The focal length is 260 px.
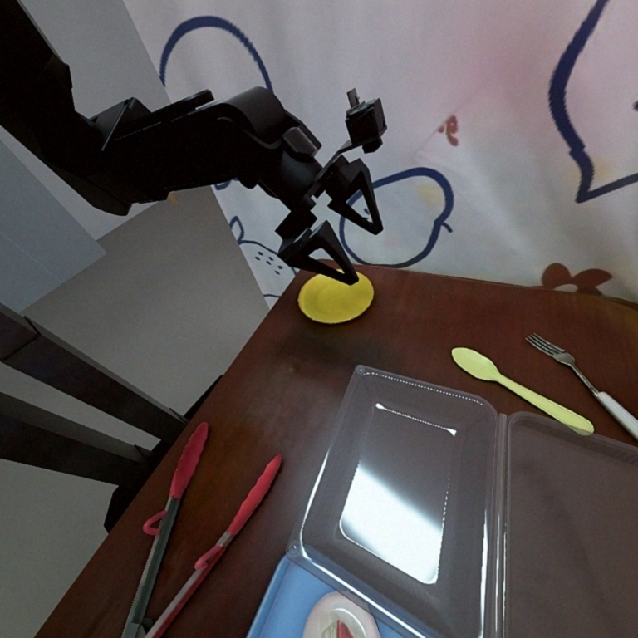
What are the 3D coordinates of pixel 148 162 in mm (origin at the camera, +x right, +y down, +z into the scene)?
(-207, -190, 318)

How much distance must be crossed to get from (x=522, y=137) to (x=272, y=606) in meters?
0.586

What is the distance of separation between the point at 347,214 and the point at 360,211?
14.4cm

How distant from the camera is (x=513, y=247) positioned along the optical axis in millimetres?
422

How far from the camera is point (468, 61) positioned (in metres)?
0.283

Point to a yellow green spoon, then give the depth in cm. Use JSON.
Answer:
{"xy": [569, 417], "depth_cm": 32.0}

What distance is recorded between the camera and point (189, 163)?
0.994 feet

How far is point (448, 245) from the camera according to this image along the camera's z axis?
0.464m

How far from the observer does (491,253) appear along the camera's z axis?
44.4 centimetres

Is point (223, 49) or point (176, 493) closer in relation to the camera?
point (176, 493)

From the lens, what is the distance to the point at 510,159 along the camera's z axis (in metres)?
0.338

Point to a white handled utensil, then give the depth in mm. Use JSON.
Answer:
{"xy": [608, 401], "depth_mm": 320}

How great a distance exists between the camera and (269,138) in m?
0.253

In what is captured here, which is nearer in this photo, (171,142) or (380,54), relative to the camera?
(171,142)

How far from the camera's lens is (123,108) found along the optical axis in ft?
1.076

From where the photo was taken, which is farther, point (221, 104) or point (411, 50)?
point (411, 50)

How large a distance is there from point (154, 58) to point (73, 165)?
26.7 cm

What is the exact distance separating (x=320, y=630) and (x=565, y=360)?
423 millimetres

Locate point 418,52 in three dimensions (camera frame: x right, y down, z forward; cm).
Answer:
(11.1, -29.9, 29.4)
